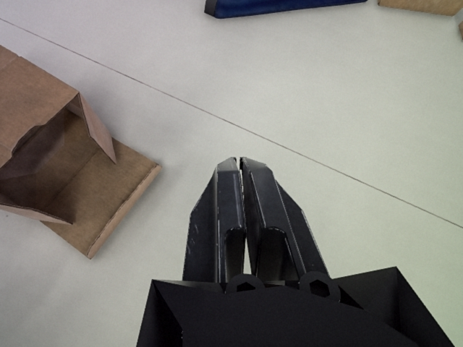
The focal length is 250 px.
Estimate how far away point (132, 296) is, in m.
0.21
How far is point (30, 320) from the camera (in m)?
0.20
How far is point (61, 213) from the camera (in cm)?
22.8
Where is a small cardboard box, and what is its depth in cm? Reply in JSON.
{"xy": [40, 121], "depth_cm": 18.4}
